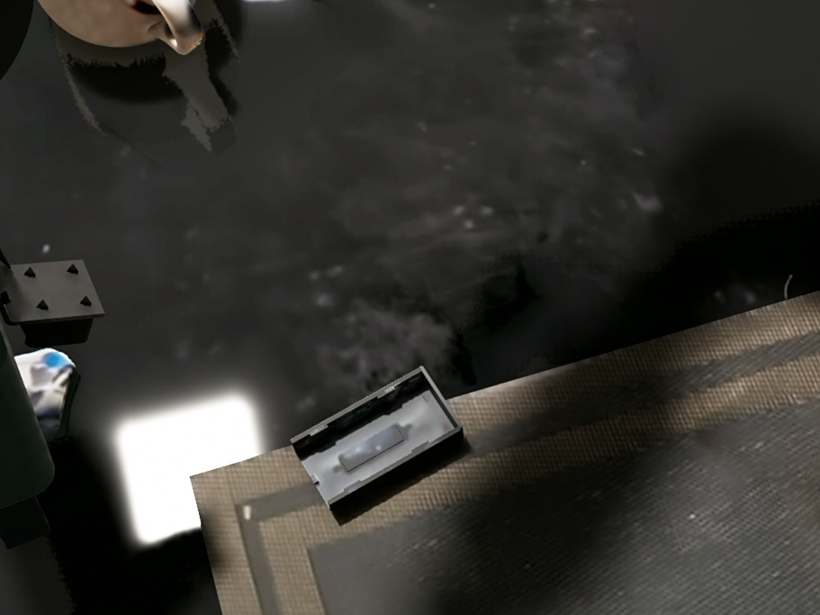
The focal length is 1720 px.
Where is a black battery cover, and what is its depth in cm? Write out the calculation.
Location: (342, 458)
Endpoints: (309, 476), (445, 400)
Span in pixels = sqrt((445 - 309)**2 + (476 - 400)**2) = 156 px
Physical span ~ 6.4 cm
Depth = focal length * physical span / span in pixels = 1720 * 6.4 / 156 = 70.6 cm
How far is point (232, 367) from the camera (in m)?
0.745
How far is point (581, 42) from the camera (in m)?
0.814
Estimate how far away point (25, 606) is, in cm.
70.0
